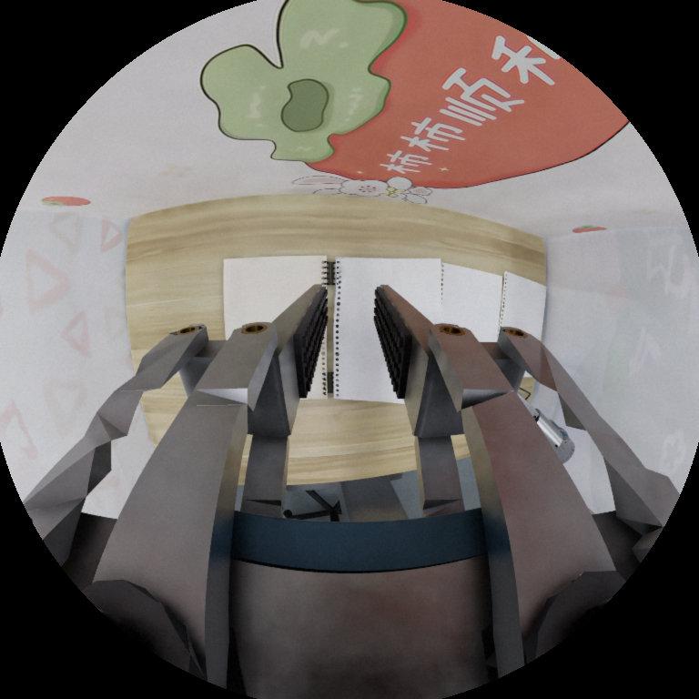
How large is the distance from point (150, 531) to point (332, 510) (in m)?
1.600

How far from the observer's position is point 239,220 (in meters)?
0.373

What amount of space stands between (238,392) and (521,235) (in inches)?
27.45

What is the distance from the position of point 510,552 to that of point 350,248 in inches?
17.82

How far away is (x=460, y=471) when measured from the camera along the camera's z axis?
5.173ft

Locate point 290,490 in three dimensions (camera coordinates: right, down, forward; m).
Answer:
(-0.267, 0.640, 0.989)

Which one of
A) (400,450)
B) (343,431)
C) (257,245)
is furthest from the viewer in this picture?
(400,450)

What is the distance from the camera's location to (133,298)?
35.6 cm

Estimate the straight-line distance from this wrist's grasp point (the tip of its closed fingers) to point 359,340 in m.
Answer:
0.284

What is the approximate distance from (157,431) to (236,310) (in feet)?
1.120

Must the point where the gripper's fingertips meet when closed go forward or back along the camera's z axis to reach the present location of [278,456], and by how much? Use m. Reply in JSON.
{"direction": "back", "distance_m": 0.079}

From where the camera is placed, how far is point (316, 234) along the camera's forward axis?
1.324 feet

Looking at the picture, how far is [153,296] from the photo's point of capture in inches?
14.43

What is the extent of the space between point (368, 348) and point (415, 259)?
0.170m

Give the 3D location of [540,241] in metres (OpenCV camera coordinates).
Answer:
(0.515, -0.291, 0.490)

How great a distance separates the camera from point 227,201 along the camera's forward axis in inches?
14.14

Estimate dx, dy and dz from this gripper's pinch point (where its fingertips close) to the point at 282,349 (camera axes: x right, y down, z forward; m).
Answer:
(-0.015, 0.024, -0.079)

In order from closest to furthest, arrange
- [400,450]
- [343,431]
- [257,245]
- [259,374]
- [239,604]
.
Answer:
1. [239,604]
2. [259,374]
3. [257,245]
4. [343,431]
5. [400,450]

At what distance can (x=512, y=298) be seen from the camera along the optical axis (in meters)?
0.502

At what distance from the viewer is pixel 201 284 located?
383 millimetres

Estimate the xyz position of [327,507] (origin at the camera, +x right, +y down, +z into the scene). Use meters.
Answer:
(-0.133, 0.943, 1.279)

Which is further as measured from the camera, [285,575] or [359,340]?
[359,340]

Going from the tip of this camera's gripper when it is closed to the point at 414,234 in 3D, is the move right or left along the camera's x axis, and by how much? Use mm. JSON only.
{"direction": "right", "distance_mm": 124}

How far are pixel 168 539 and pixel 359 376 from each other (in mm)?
419

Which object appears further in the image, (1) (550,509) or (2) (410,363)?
(2) (410,363)

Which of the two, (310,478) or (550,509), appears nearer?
(550,509)

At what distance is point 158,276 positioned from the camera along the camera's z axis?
36.1cm
